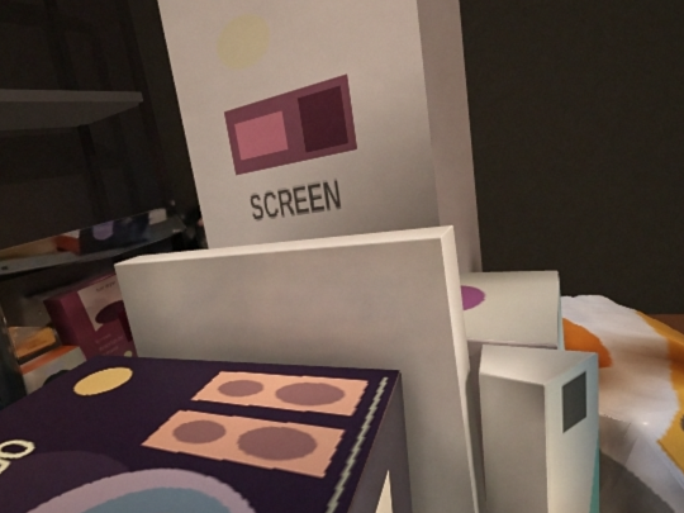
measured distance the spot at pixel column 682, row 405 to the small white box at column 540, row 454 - 20.4 cm
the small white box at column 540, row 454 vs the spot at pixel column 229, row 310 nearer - the small white box at column 540, row 454
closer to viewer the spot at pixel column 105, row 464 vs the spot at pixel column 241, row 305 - the spot at pixel column 105, row 464
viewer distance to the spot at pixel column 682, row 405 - 31.0 cm
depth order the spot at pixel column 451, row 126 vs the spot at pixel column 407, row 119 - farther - the spot at pixel column 451, row 126
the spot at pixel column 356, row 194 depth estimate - 36.7 cm
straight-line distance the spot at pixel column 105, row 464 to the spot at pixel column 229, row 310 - 7.6 cm
